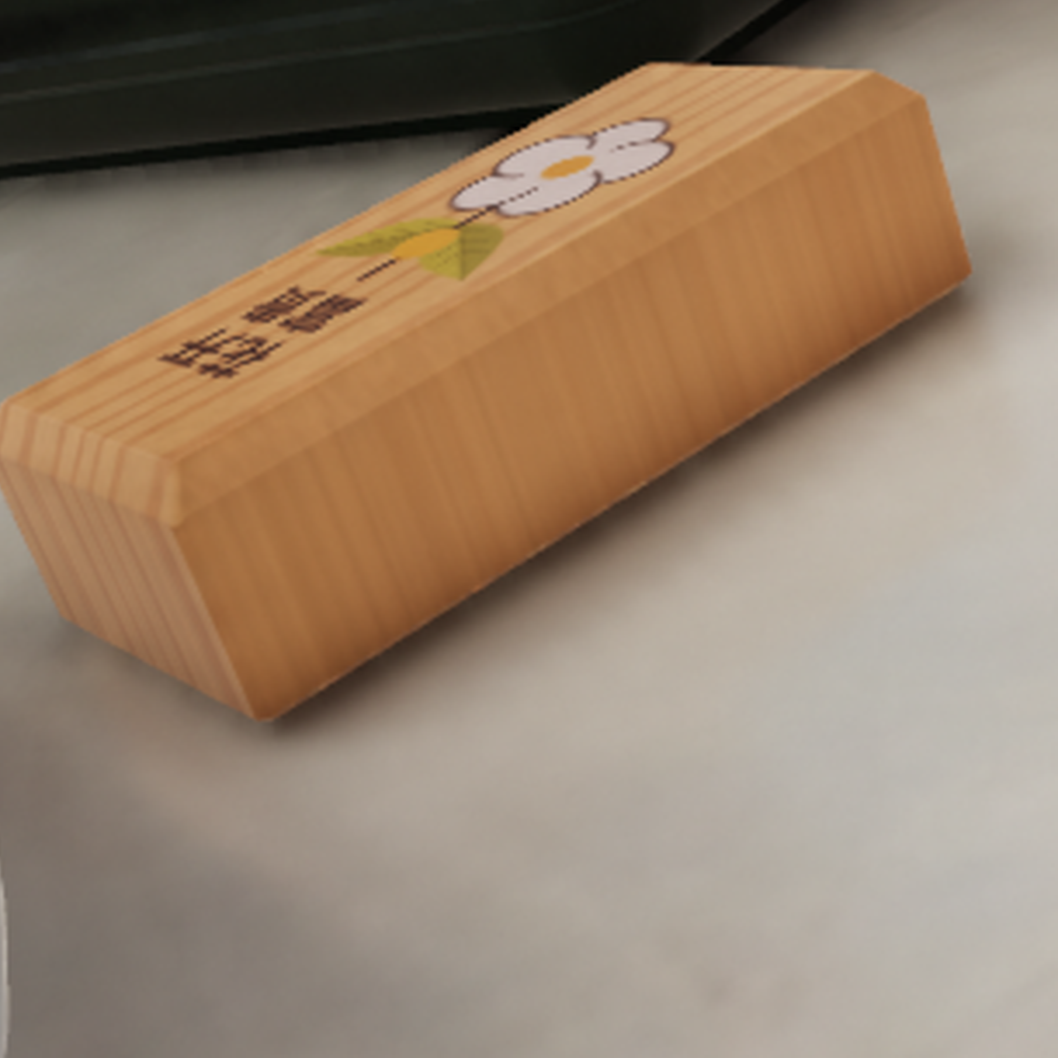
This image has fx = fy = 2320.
What's the distance to the small wooden block located at (x=300, y=445) from the camera position?
(A) 13.2cm (B) 6.5cm (C) 9.3cm (D) 18.8cm
(A) 13.2cm
From end to end, how long is the small wooden block located at (x=300, y=445)?
(A) 6.5cm (B) 13.1cm
(A) 6.5cm
